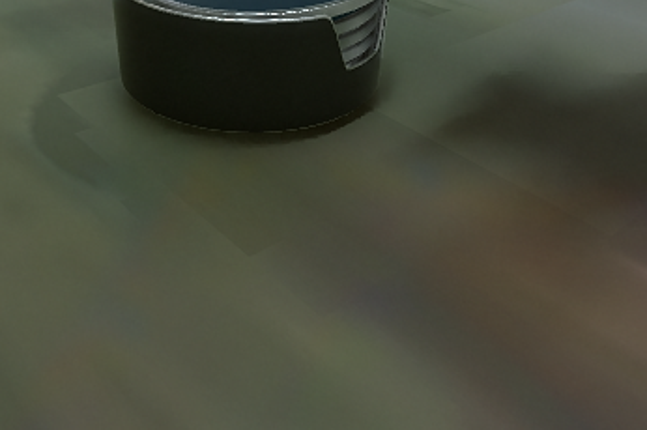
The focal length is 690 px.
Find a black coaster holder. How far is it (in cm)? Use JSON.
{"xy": [245, 55], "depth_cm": 24.3}
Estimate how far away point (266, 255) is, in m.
0.20
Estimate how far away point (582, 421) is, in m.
0.16
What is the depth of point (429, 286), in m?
0.20
